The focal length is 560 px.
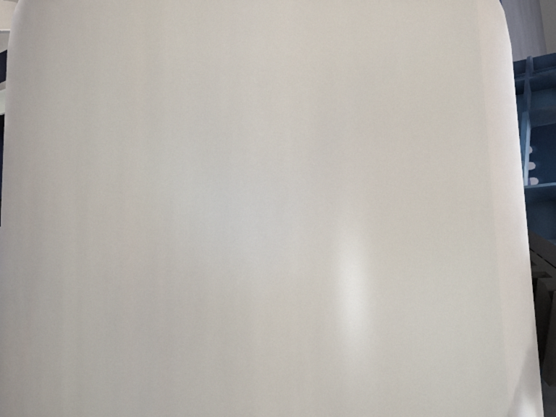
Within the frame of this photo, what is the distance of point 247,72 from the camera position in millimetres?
50

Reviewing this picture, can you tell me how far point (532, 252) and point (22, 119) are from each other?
2.72 inches

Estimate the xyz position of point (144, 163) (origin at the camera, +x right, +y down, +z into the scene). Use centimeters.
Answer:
(-1.2, -0.4, 5.1)

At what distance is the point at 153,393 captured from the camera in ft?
0.157

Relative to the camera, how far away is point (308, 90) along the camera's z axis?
5.0 centimetres

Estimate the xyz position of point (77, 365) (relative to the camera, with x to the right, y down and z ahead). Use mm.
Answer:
(-18, 14, 51)

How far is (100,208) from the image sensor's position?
0.170 ft

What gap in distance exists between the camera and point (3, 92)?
289 mm

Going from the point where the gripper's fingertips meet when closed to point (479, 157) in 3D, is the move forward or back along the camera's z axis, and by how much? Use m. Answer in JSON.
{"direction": "back", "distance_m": 0.040}

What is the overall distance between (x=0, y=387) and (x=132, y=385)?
22mm

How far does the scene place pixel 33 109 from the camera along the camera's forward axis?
59 millimetres

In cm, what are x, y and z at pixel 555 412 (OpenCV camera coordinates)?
(10.0, 7.3, 20.1)

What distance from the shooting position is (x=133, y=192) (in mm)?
51

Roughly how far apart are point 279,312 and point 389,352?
0.010 meters

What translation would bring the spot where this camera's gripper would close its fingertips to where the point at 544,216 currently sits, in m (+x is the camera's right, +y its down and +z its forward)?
(0.189, -0.003, 0.296)

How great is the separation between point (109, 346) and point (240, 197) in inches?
0.70

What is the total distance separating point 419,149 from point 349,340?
0.019m

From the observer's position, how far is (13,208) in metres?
0.061

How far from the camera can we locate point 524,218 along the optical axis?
0.222 feet

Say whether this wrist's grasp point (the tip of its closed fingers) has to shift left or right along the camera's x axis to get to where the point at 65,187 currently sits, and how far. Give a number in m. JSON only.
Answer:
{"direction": "left", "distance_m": 0.018}

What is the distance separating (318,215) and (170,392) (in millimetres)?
20

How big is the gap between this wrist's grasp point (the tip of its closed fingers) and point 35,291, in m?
0.047
